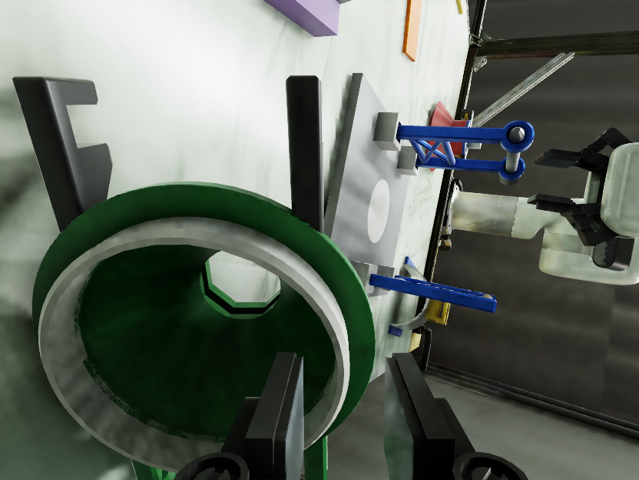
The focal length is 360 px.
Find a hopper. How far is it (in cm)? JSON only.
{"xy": [134, 305], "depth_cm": 14.9}
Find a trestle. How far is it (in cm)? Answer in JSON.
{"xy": [440, 137], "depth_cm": 35.2}
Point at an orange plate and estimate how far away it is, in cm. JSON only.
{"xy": [411, 10], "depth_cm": 42.8}
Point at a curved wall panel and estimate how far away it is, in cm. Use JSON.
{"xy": [428, 313], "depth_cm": 61.0}
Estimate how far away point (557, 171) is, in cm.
124.6
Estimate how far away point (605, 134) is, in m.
0.42
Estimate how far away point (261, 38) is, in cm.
21.3
